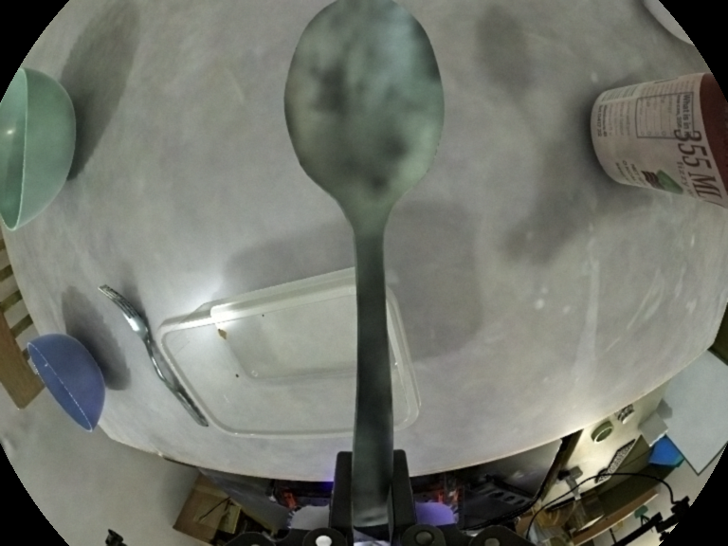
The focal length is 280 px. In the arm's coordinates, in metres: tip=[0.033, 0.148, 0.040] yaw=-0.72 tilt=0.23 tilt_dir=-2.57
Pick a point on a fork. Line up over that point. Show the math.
Fork: at (142, 334)
Spot straight below the gripper: (377, 338)
Gap right in the image ≈ -0.223 m
Gap up in the image ≈ -0.020 m
Image right, in the arm's axes = (cos(yaw), sin(yaw)) = (cos(-0.72), sin(-0.72)) = (0.752, -0.659)
Image up, in the arm's axes = (-sin(yaw), cos(yaw)) = (0.659, 0.752)
Move = gap right × image right + gap up × image up = -0.223 × (0.752, -0.659) + (-0.020) × (0.659, 0.752) = (-0.181, 0.132) m
New position = tip + move = (0.033, 0.148) + (-0.181, 0.132) = (-0.148, 0.280) m
Distance to move = √((-0.181)² + 0.132²) = 0.224 m
Lined up to begin with (within 0.02 m)? 0.224 ≥ 0.02, so no
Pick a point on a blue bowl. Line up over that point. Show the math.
Blue bowl: at (65, 357)
Spot straight below the gripper: (377, 338)
Gap right in the image ≈ -0.363 m
Gap up in the image ≈ -0.051 m
Image right, in the arm's axes = (cos(yaw), sin(yaw)) = (cos(-0.72), sin(-0.72)) = (0.752, -0.659)
Image up, in the arm's axes = (-sin(yaw), cos(yaw)) = (0.659, 0.752)
Move = gap right × image right + gap up × image up = -0.363 × (0.752, -0.659) + (-0.051) × (0.659, 0.752) = (-0.307, 0.201) m
New position = tip + move = (0.033, 0.148) + (-0.307, 0.201) = (-0.274, 0.349) m
Distance to move = √((-0.307)² + 0.201²) = 0.367 m
Lined up to begin with (within 0.02 m)? 0.367 ≥ 0.02, so no
